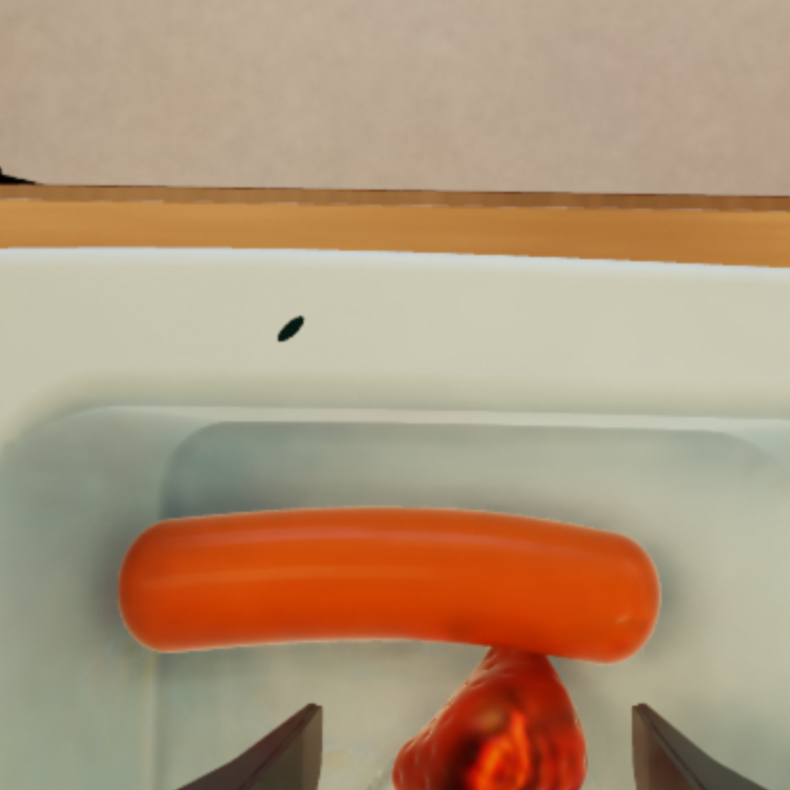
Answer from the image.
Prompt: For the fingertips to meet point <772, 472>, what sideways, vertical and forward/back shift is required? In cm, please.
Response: Right by 6.8 cm, up by 5.0 cm, forward by 2.5 cm

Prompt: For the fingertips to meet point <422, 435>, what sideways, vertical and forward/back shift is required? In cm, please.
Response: Left by 1.3 cm, up by 5.9 cm, forward by 2.4 cm

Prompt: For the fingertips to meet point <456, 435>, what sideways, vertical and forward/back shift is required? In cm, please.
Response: Left by 0.5 cm, up by 5.9 cm, forward by 2.4 cm

